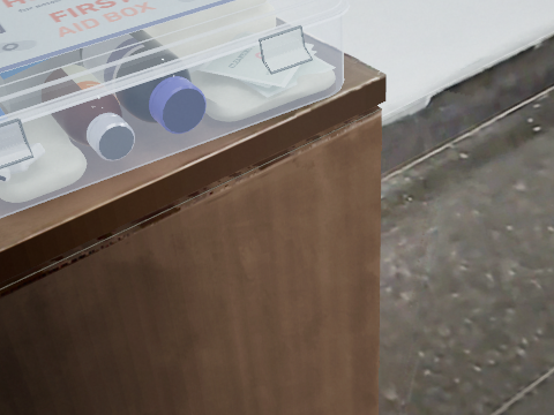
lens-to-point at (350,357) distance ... 56.3 cm
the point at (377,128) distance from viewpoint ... 47.0 cm
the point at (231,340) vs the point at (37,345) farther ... the point at (231,340)
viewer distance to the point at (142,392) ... 45.4 cm
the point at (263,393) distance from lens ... 52.2 cm
